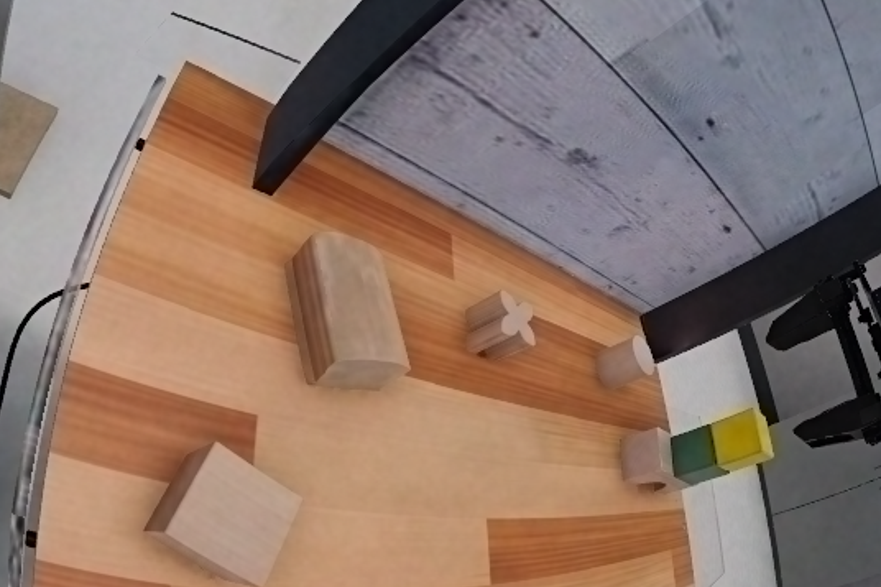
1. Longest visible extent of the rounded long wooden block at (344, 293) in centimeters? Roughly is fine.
6 centimetres.
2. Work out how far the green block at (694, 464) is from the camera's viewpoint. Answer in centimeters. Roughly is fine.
27 centimetres.
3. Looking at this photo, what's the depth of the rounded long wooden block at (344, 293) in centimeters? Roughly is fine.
18 centimetres.
